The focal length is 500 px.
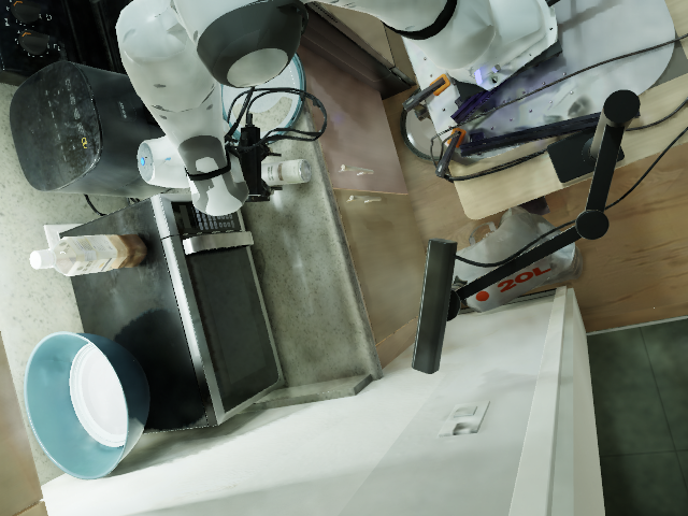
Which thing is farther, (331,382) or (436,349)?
(331,382)

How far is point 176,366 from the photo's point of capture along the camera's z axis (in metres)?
1.02

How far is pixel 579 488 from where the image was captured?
529 millimetres

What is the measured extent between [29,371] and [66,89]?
0.59 metres

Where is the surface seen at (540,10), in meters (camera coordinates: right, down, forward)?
(0.362, -0.457, 0.919)

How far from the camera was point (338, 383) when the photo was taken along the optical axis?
3.749ft

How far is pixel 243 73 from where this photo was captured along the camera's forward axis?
1.689ft

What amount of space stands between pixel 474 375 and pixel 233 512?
519 millimetres

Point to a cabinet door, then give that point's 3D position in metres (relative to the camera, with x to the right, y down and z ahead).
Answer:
(399, 295), at (0.166, 0.111, 1.491)

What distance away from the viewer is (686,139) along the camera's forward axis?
2.983 feet

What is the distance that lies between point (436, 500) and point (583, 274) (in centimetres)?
141.7

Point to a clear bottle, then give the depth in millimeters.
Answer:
[112,247], 943 millimeters

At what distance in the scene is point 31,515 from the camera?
0.72m

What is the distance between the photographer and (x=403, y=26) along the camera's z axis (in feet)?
2.17

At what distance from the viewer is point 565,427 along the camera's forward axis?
2.067ft

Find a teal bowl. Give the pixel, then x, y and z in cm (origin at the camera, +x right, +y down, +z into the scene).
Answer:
(51, 368), at (-62.3, 23.4, 105.9)

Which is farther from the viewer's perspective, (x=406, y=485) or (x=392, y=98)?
(x=392, y=98)

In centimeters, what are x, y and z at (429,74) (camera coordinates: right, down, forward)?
(18.7, -40.1, 108.9)

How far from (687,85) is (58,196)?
1374 millimetres

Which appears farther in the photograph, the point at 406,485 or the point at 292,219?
the point at 292,219

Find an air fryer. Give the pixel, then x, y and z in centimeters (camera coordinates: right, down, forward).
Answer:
[69, 129], at (-58.7, -27.5, 106.5)
